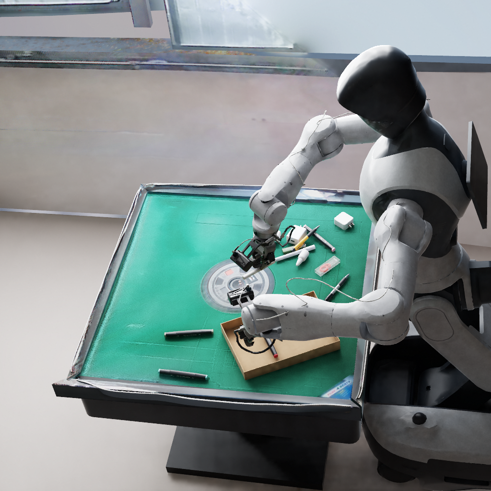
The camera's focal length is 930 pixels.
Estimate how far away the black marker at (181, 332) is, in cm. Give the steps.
True size ≈ 15.4 cm
Endpoints: (164, 334), (213, 331)
Size in the image = √((213 - 164)² + (334 - 331)²) = 49 px
Depth = focal length · true size / size in the image = 930 · 15.4 / 49 = 292.3 cm
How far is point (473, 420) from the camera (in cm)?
303.4
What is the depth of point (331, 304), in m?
2.254
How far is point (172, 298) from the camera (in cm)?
301.2
